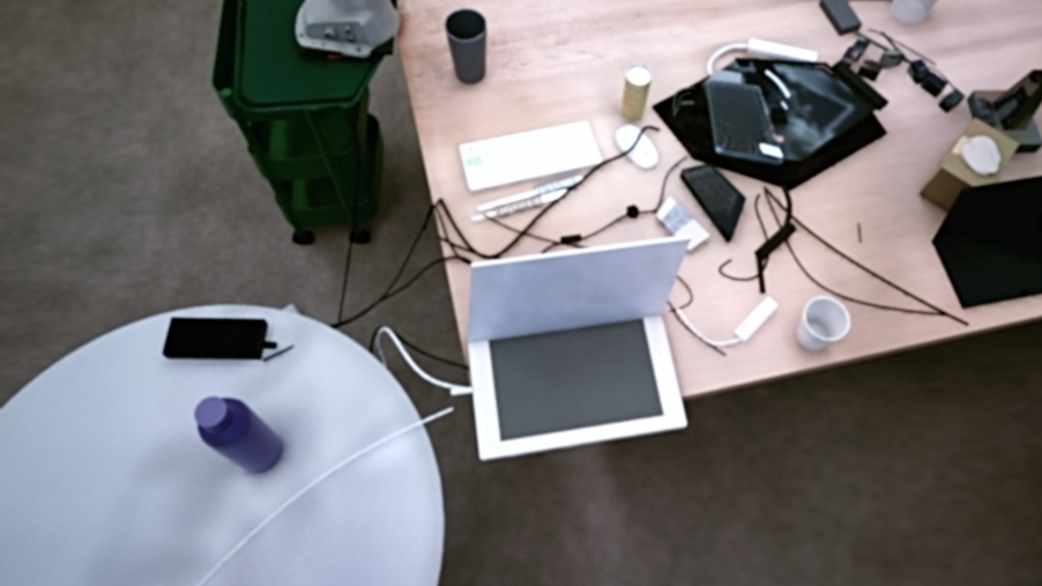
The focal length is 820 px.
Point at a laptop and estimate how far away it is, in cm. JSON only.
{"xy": [528, 343], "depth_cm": 149.0}
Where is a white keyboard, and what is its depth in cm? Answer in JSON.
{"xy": [504, 161], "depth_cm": 168.7}
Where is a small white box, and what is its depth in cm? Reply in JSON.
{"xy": [671, 222], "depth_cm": 163.1}
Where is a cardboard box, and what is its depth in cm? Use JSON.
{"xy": [960, 172], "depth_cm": 162.1}
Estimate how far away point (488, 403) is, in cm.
143.2
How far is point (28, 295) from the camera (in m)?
2.254
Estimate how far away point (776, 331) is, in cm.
155.3
